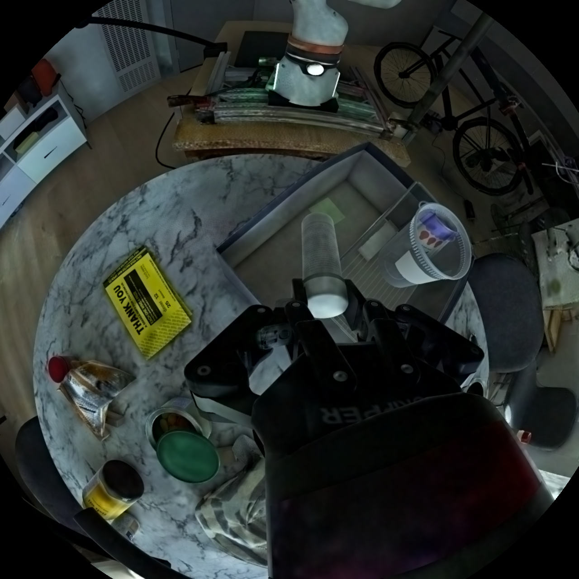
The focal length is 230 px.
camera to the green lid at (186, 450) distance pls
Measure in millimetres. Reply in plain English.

I'd estimate 233 mm.

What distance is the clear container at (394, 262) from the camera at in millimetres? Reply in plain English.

336 mm from the camera.

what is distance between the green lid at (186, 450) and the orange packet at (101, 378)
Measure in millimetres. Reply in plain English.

They're about 158 mm apart.

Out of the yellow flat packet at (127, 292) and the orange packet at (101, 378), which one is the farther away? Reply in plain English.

The yellow flat packet is deeper.

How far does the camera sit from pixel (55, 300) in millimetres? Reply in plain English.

292 mm or so.

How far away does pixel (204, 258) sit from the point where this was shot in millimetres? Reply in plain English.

The camera is 356 mm from pixel (204, 258).

